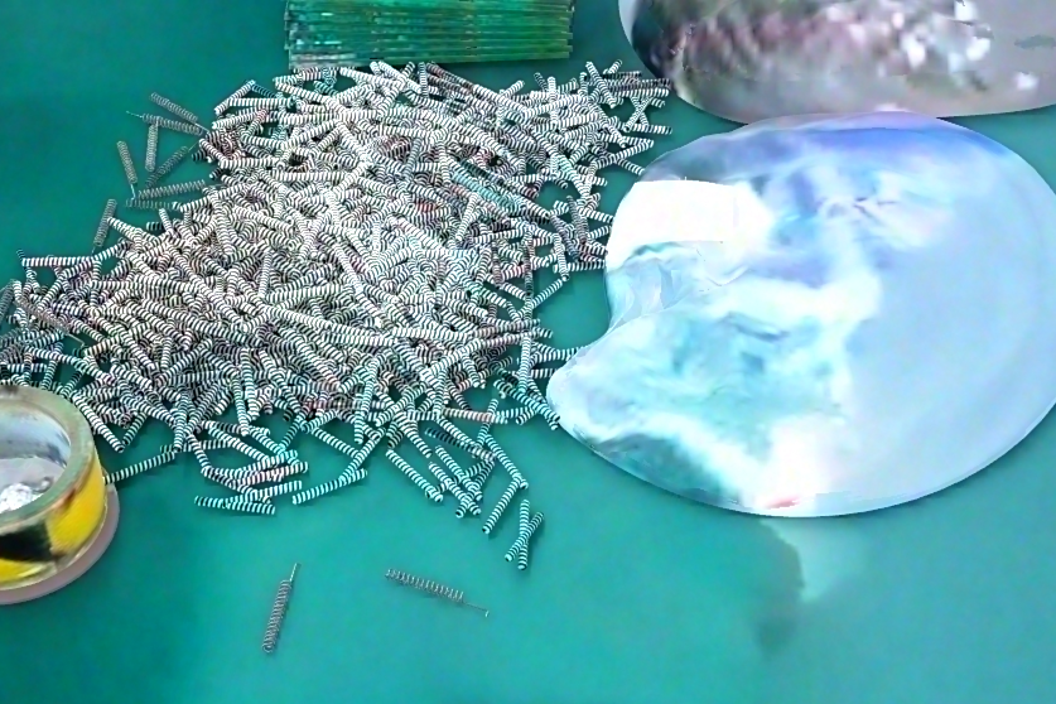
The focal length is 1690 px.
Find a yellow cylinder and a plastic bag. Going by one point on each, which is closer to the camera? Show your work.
Yellow cylinder: pixel (42, 500), depth ≈ 78.7 cm
Plastic bag: pixel (731, 327), depth ≈ 88.5 cm
Compare the depths: 78.7 < 88.5
Closer: yellow cylinder
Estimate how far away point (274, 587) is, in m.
0.81
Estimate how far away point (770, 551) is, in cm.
82.2
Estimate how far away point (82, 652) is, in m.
0.79
